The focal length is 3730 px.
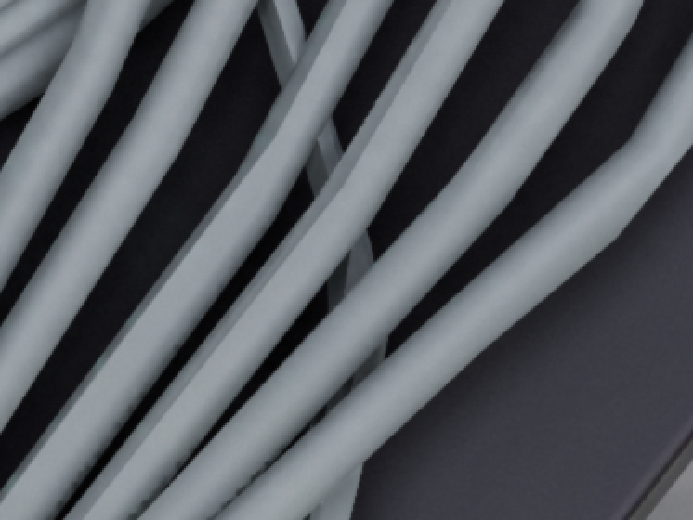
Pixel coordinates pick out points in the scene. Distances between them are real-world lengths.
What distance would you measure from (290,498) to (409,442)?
27 mm

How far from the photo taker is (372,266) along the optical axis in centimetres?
36.7

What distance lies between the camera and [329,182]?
368 millimetres

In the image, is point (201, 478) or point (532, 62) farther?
point (532, 62)

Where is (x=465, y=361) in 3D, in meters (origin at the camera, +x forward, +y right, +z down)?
(0.363, 0.012, 0.010)

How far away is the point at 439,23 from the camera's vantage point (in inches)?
14.63

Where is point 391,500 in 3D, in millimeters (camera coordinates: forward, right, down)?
(377, 5, 24)

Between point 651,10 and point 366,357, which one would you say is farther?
point 651,10

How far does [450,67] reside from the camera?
37.1cm

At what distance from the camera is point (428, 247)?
0.366 m

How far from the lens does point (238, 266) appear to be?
0.372m

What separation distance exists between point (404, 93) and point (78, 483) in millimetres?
50

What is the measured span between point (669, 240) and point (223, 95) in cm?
4.9

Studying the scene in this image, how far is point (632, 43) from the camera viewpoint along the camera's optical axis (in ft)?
1.284

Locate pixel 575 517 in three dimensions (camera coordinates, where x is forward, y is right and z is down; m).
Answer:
(0.377, 0.023, 0.026)

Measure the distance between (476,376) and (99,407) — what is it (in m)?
0.041

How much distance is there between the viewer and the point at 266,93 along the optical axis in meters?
0.390

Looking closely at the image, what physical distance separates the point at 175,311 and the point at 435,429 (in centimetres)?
3.1

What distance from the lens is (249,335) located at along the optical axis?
1.190 feet

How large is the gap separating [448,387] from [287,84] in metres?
0.035

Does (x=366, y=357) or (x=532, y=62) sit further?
(x=532, y=62)
